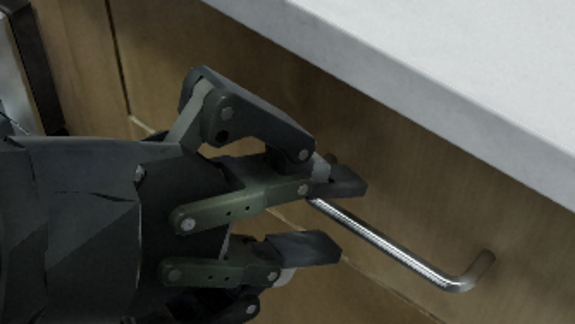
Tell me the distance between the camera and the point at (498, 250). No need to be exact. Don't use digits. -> thirty-eight centimetres
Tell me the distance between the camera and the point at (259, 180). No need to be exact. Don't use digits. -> thirty-three centimetres
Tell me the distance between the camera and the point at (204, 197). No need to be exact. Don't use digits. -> thirty-one centimetres
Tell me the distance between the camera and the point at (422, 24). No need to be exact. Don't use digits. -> thirty-three centimetres
